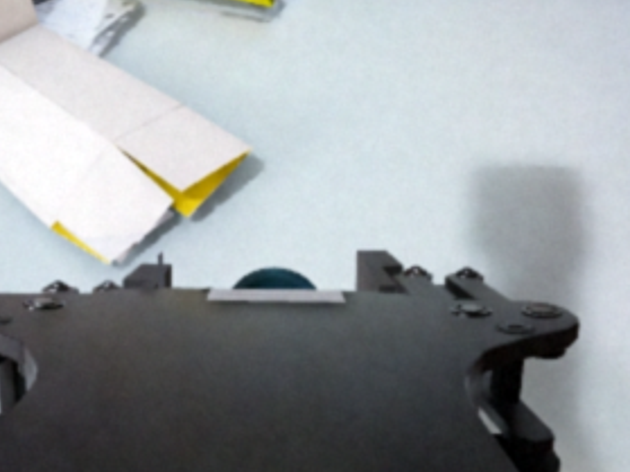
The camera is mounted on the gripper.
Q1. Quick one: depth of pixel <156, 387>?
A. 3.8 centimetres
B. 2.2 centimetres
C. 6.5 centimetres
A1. C. 6.5 centimetres

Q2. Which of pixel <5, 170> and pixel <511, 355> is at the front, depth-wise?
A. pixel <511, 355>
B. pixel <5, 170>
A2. A. pixel <511, 355>

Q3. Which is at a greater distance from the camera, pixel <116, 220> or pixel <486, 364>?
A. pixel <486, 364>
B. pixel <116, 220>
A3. B. pixel <116, 220>

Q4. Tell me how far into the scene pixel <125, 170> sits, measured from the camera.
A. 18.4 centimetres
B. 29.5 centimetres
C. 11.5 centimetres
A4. B. 29.5 centimetres

